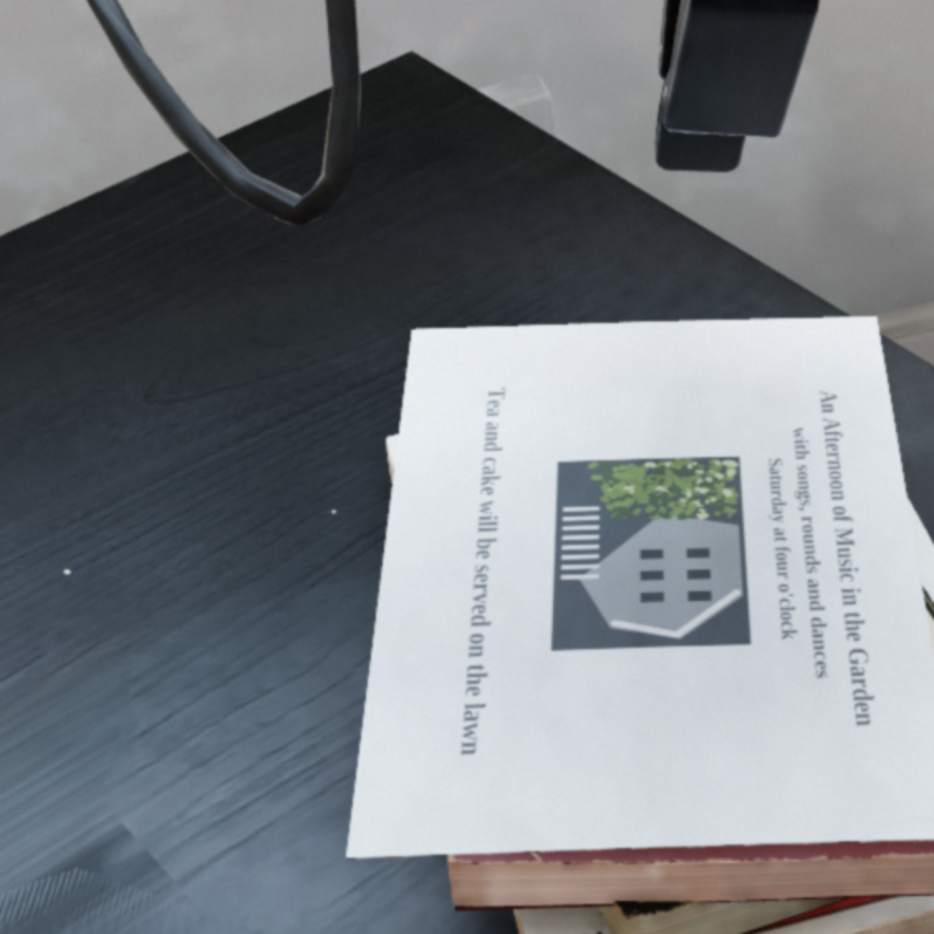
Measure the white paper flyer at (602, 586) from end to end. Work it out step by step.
True span ≈ 12.8 cm
Edge pixels: (379, 594), (920, 576)
Span in pixels = √((920 − 379)² + (594 − 576)²) = 541 px
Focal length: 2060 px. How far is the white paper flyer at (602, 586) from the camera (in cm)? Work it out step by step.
Depth = focal length × true span / span in pixels = 2060 × 12.8 / 541 = 48.7 cm
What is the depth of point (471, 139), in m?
0.722
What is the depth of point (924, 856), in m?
0.431
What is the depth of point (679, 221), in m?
0.683
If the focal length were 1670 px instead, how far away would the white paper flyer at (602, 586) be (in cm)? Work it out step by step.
Depth = focal length × true span / span in pixels = 1670 × 12.8 / 541 = 39.5 cm
